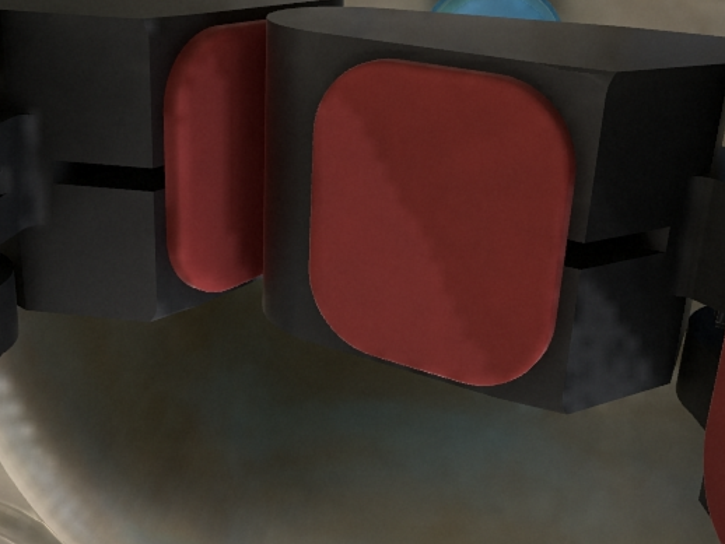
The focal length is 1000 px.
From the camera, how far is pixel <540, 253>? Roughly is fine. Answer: approximately 10 cm
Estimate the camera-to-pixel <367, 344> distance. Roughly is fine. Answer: approximately 12 cm
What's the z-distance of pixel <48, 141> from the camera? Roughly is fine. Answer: approximately 12 cm
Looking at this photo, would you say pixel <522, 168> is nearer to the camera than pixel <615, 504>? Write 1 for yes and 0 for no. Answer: 1
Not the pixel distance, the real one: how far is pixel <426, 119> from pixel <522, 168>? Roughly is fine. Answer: approximately 1 cm
